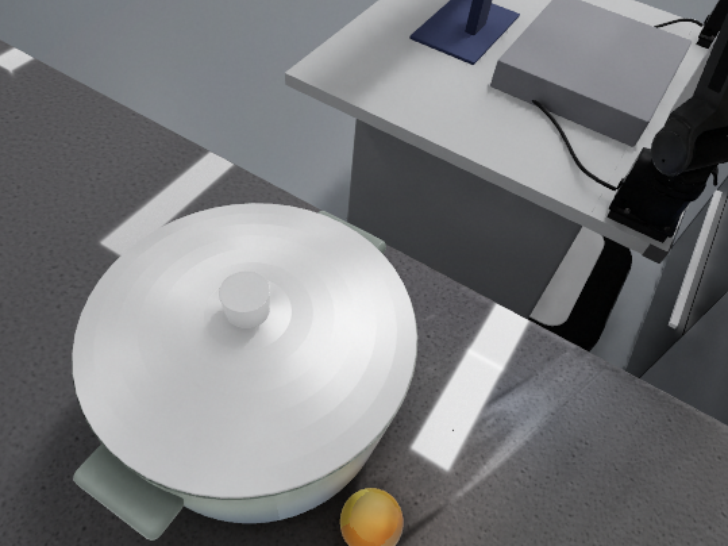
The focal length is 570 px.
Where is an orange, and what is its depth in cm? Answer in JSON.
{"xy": [373, 534], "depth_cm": 44.5}
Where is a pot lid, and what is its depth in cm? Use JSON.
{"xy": [249, 339], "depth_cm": 41.1}
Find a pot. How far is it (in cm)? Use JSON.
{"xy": [103, 472], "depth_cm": 39.3}
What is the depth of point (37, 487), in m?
0.494
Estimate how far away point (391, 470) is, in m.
0.521
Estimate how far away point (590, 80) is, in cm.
97.2
